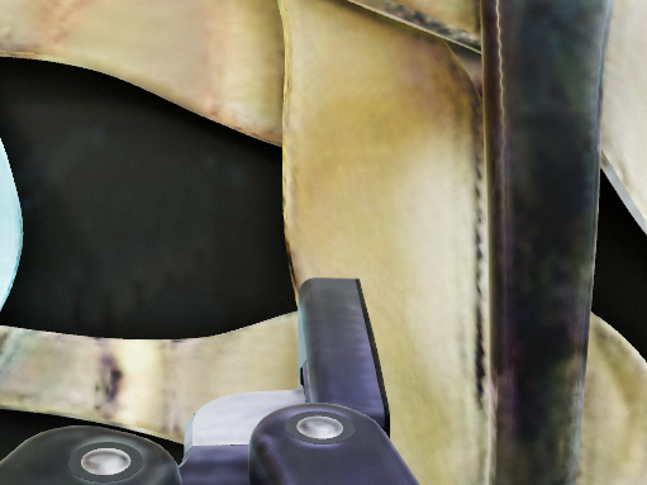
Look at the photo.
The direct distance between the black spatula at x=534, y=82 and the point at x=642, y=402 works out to 0.078 metres.
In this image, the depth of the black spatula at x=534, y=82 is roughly 0.308 metres.
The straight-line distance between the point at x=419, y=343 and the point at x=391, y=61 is 0.064 metres.
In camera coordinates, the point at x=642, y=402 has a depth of 0.328 metres.
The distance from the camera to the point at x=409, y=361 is 0.322 metres.
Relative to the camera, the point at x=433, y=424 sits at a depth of 0.319 metres.
